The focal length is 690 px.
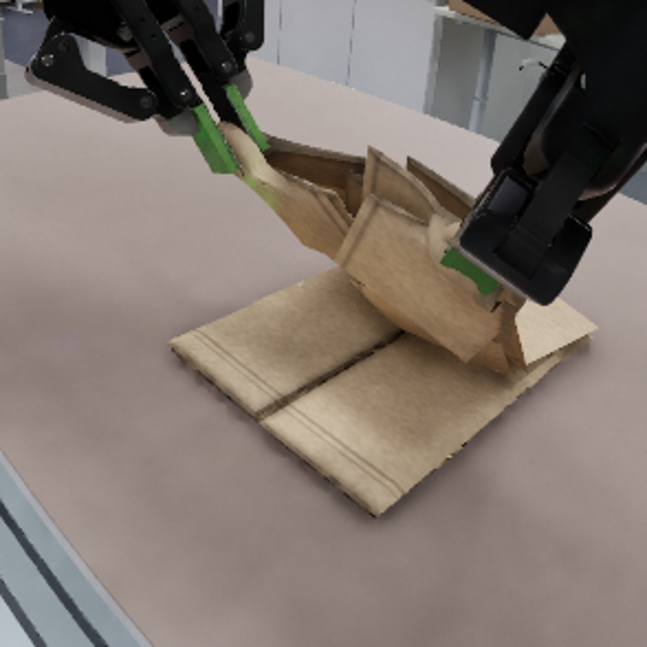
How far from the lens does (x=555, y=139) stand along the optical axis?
0.149 metres

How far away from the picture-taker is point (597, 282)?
49.3 cm

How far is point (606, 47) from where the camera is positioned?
0.128 meters

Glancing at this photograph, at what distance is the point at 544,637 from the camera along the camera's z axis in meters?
0.251

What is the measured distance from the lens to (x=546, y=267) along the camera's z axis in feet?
0.505

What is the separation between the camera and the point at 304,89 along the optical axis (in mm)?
821

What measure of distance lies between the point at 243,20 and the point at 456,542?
25.4cm

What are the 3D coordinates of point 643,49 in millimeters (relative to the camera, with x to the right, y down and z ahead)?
(66, -53, 122)

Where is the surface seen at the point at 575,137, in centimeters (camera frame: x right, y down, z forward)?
(5.9, -4.2, 15.0)

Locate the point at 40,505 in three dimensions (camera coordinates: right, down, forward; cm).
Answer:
(-12.2, 8.1, 27.7)

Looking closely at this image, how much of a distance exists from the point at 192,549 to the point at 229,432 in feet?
0.236

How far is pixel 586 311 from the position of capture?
457 mm

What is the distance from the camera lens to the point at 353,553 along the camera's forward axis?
0.914ft

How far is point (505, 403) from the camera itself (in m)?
0.357

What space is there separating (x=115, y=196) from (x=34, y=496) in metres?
0.306

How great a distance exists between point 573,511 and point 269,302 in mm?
208
